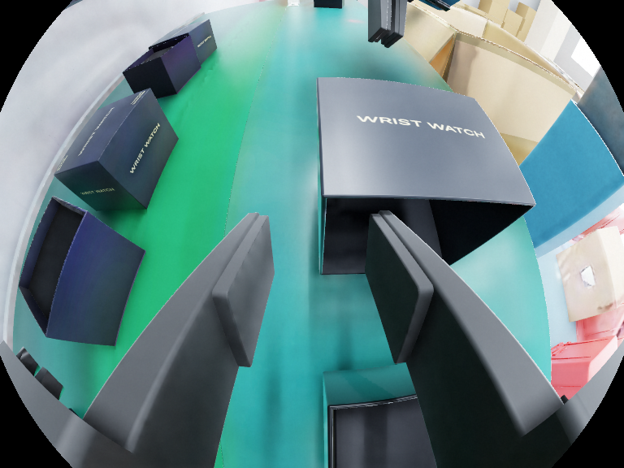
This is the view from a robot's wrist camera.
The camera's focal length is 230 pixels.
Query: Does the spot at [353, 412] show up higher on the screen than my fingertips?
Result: No
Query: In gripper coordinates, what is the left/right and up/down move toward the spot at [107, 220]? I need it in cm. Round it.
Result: 22 cm left, then 2 cm down
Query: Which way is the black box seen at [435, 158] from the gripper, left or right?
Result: Right
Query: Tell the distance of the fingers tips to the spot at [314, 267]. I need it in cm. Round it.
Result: Approx. 8 cm
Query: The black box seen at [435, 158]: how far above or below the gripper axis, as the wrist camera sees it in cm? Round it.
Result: 3 cm up
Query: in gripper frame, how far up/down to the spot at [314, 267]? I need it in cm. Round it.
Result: 5 cm down
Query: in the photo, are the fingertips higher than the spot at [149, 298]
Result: Yes
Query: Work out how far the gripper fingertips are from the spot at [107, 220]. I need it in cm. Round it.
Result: Approx. 24 cm
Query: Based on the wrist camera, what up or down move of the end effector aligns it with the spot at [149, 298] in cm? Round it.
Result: 7 cm down
